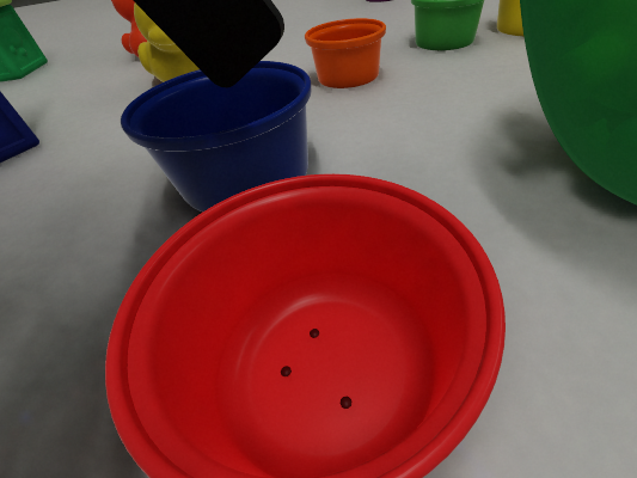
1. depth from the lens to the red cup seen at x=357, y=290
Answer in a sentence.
The image puts the red cup seen at x=357, y=290 at a depth of 10.3 centimeters.
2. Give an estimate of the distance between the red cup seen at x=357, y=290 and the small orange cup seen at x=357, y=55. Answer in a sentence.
The estimated distance from the small orange cup seen at x=357, y=55 to the red cup seen at x=357, y=290 is 17.2 centimeters.
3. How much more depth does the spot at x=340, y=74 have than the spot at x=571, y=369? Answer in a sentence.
Along the optical axis, the spot at x=340, y=74 lies beyond the spot at x=571, y=369 by 14.0 centimeters.
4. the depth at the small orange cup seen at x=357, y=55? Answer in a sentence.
Judging by eye, the small orange cup seen at x=357, y=55 is 21.2 centimeters from the camera.
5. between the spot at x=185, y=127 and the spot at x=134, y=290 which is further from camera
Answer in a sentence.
Between the spot at x=185, y=127 and the spot at x=134, y=290, the one lying at greater depth is the spot at x=185, y=127.
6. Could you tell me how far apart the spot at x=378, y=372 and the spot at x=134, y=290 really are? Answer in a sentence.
Measured in 3D, the distance from the spot at x=378, y=372 to the spot at x=134, y=290 is 6.0 centimeters.
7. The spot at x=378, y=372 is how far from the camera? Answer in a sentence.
From the lens, the spot at x=378, y=372 is about 8.7 centimeters away.
